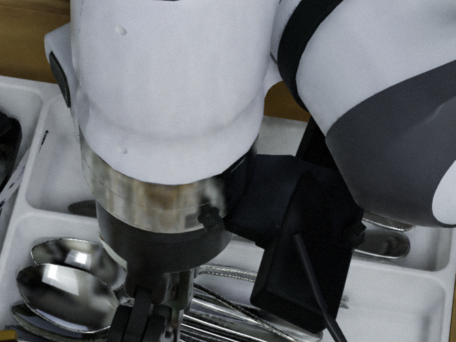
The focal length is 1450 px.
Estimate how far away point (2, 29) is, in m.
0.974
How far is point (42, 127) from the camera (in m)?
0.945
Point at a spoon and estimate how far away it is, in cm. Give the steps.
Location: (71, 308)
Edges: (53, 323), (77, 269)
Size in pixels = sqrt((77 - 53)^2 + (323 - 269)^2) = 59 px
Real size ≈ 3.8 cm
Distance from the camera = focal length * real size / size in pixels = 1450 * 3.8 / 59 = 93.4 cm
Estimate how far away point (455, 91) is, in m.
0.566
